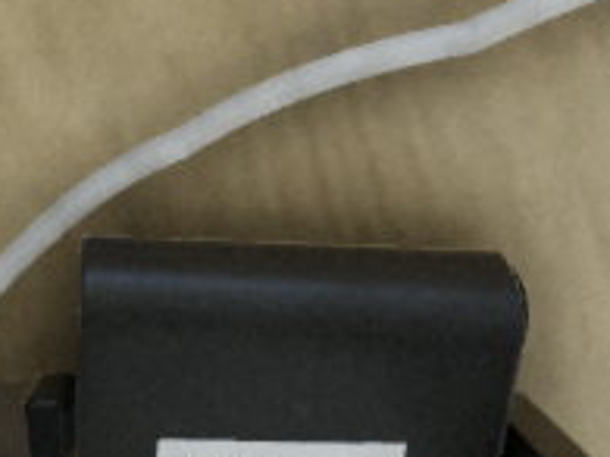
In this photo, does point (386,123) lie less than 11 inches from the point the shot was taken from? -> Yes.
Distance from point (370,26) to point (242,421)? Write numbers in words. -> Two inches.
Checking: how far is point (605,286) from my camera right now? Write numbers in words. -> Seven inches.
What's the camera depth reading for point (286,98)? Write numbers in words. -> Six inches.
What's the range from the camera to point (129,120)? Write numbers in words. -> Six inches.
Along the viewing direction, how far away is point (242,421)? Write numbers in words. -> Six inches.
